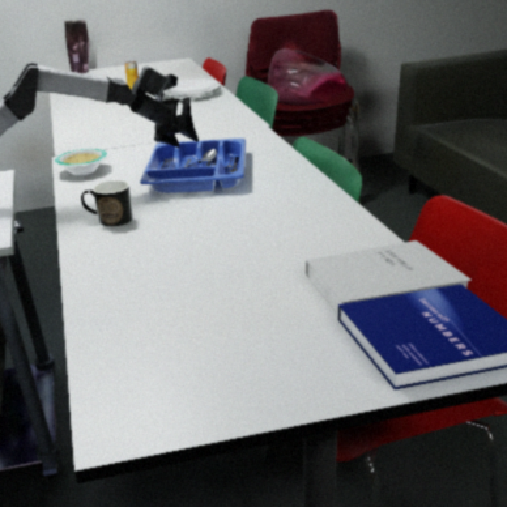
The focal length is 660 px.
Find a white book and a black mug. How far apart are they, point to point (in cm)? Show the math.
White book: pixel (384, 276), depth: about 124.7 cm
Black mug: pixel (115, 201), depth: about 162.1 cm
Difference across the image: about 58.4 cm
Depth difference = 162.1 - 124.7 = 37.4 cm
Straight-line distance = sqrt(difference across the image^2 + depth difference^2) = sqrt(58.4^2 + 37.4^2) = 69.3 cm
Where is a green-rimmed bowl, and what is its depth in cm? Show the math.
Location: (77, 170)
Opposite edges: (56, 164), (103, 159)
Apparent size = sqrt((103 - 56)^2 + (164 - 159)^2) = 47 px
Real size: about 14.2 cm
Distance = focal length * real size / apparent size = 660 * 14.2 / 47 = 199.4 cm
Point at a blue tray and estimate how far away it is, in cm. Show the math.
Location: (190, 183)
Opposite edges: (145, 169), (245, 163)
Apparent size = sqrt((245 - 145)^2 + (169 - 163)^2) = 100 px
Real size: about 28.2 cm
Distance = focal length * real size / apparent size = 660 * 28.2 / 100 = 186.1 cm
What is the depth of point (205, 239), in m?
1.541
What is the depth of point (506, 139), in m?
2.906
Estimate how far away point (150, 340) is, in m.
1.195
